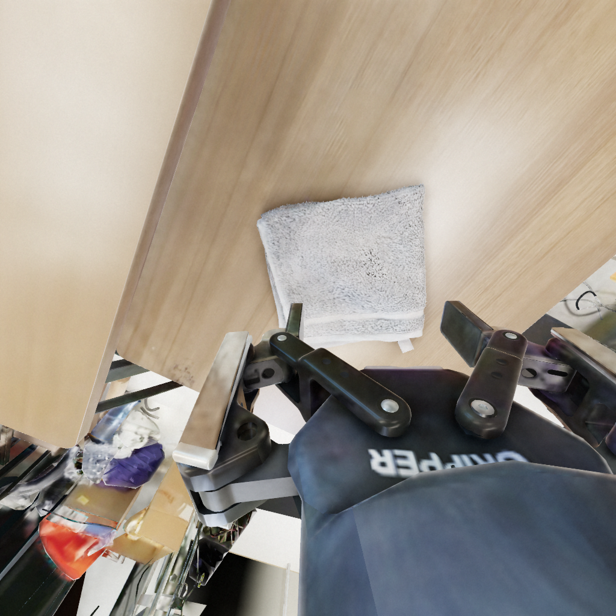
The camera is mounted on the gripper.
**What's the camera depth reading for the grey towel @ (346, 265)? Answer in meters.**
0.269 m

**i need the depth for point (40, 355)
Answer in meters.**
0.206 m

**Give the depth of point (392, 156) relative to the camera. Answer in meters.**
0.245 m

